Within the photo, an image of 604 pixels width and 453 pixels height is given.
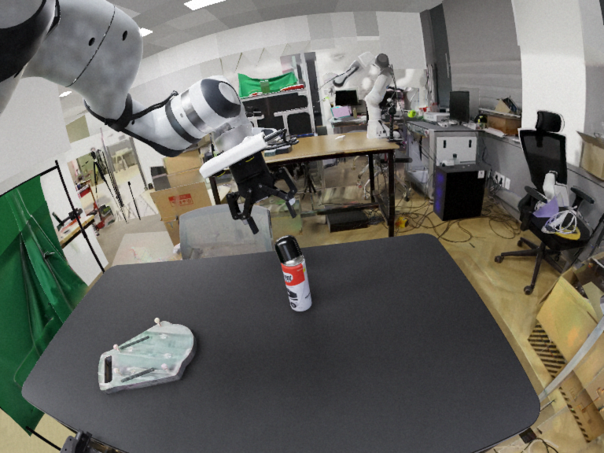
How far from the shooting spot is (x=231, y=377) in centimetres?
47.0

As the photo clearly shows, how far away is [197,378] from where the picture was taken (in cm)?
46.7

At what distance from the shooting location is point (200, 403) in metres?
0.41

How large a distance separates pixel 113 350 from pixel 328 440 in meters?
0.56

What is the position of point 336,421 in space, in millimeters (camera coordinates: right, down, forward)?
(60, 333, 364)

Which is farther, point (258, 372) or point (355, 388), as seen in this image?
point (258, 372)

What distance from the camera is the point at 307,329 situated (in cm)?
56.8

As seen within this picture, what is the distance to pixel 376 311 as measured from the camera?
582mm

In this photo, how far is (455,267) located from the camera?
0.66 metres

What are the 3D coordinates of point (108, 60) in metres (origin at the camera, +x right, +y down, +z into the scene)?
(-0.204, -0.175, 0.187)

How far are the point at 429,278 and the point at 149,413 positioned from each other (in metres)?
0.74

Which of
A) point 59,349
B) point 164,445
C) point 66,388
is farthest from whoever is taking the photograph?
point 59,349

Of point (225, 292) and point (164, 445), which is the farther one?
point (225, 292)

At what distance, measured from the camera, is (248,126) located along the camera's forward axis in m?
0.50

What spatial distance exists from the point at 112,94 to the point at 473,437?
0.72m

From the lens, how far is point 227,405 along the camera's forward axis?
0.41 metres

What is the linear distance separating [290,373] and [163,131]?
51.2 centimetres

